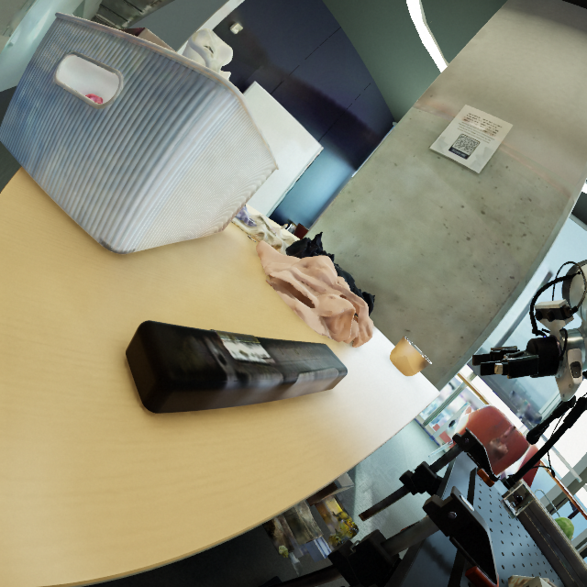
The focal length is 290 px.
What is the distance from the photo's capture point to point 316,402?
244mm

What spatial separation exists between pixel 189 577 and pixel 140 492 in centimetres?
81.3

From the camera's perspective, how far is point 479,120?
0.786 m

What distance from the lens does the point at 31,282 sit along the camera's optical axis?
11.8cm

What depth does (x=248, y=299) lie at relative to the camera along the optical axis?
342mm

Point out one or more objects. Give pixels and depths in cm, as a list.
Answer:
- white storage box (151, 127): 17.2 cm
- long black box (175, 379): 11.7 cm
- shiny metal cup (403, 359): 56.6 cm

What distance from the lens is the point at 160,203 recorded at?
0.212m

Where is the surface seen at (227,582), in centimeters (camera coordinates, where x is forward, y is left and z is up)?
(51.1, 18.6, -82.1)

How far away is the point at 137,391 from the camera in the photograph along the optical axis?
12.6 centimetres

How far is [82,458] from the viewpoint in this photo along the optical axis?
0.076 m

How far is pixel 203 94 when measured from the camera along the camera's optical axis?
0.540ft

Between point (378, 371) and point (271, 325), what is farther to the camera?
point (378, 371)

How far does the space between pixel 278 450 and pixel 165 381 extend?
87 mm

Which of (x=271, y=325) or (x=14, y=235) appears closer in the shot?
(x=14, y=235)

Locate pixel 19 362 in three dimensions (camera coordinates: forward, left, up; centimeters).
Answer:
(8.3, 11.8, -3.0)

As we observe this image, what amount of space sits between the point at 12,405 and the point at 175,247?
27.1 centimetres

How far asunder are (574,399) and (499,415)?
1.538 meters

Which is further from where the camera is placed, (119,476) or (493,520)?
(493,520)
